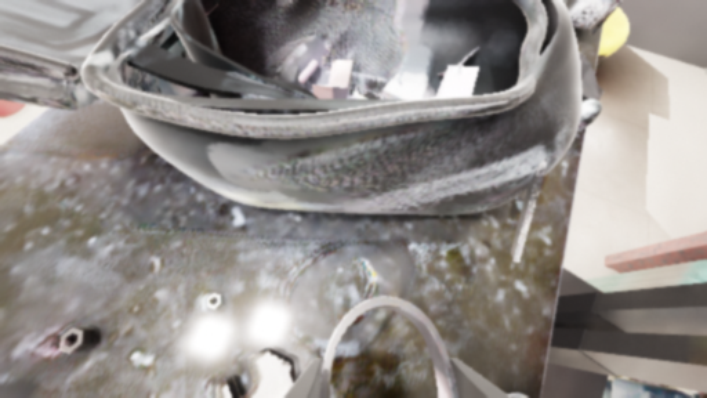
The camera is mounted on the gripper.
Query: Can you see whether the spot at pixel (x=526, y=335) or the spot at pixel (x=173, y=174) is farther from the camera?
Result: The spot at pixel (x=173, y=174) is deeper.
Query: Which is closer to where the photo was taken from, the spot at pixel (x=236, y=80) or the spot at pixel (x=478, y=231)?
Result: the spot at pixel (x=236, y=80)
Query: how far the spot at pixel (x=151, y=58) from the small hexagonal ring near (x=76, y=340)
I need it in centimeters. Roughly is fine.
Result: 16 cm
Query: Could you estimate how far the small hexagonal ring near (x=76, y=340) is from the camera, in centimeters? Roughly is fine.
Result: The camera is 15 cm from the small hexagonal ring near (x=76, y=340).
